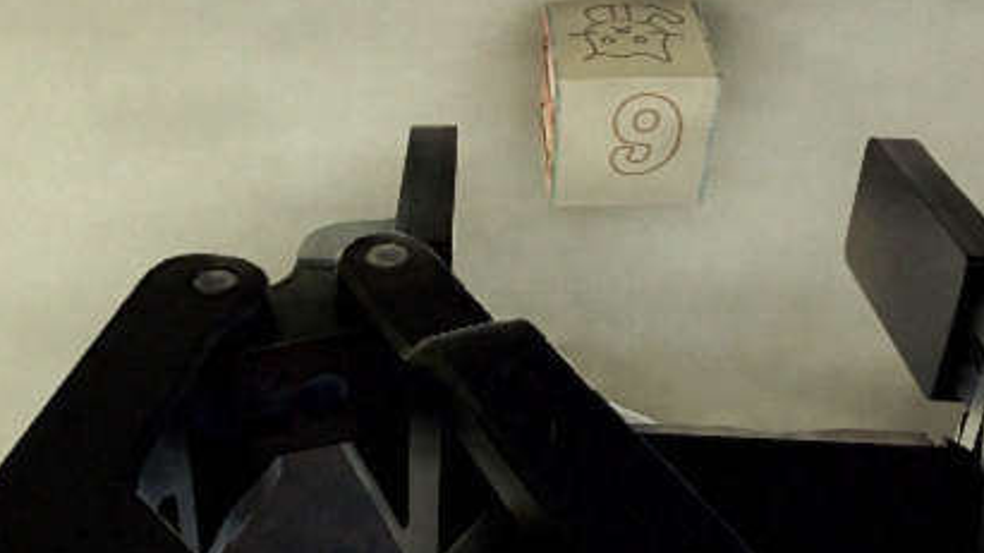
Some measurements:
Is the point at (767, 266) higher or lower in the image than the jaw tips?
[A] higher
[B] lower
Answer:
B
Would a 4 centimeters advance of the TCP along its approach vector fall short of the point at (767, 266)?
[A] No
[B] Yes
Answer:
B
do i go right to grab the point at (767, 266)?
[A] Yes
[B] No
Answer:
A
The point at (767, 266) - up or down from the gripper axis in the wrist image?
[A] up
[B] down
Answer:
B
